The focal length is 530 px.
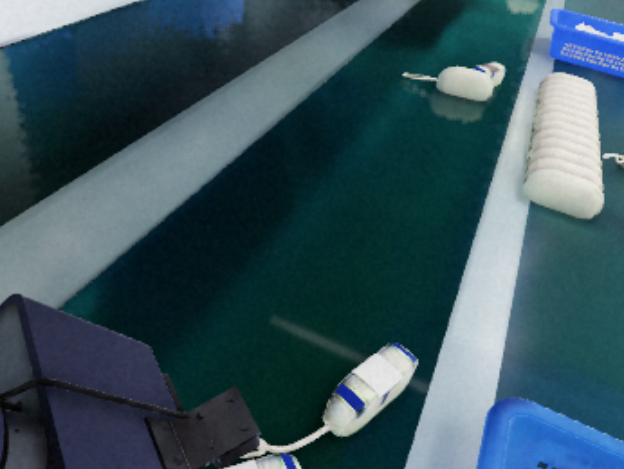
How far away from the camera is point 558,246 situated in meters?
0.628

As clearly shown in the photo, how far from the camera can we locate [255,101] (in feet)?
2.569

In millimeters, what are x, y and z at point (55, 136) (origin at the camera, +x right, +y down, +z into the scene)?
(-310, -117, 625)

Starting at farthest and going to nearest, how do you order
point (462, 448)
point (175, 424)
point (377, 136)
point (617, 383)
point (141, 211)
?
point (377, 136)
point (141, 211)
point (617, 383)
point (462, 448)
point (175, 424)

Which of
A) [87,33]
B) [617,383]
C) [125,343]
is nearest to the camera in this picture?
[125,343]

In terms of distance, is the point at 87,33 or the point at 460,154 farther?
the point at 87,33

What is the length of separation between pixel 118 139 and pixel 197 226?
0.190m

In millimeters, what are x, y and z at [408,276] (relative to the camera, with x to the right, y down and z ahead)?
(96, 43, 540)

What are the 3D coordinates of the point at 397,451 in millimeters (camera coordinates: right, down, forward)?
(61, 159, 383)

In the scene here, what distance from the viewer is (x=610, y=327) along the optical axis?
0.532 metres

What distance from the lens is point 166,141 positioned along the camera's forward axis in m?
0.655

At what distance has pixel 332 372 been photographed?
0.428 m

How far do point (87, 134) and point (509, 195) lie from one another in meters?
0.536

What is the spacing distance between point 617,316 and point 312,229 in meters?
0.319

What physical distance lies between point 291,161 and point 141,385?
46.0 cm

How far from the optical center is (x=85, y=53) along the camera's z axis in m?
0.820

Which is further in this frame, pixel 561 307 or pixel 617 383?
pixel 561 307

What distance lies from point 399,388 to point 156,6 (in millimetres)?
926

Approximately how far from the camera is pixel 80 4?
97.1 cm

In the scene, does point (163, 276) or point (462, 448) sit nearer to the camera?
point (462, 448)

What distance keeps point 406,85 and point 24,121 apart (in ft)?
1.994

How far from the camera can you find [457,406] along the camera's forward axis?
42.2cm

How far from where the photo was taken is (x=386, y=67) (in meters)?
0.990
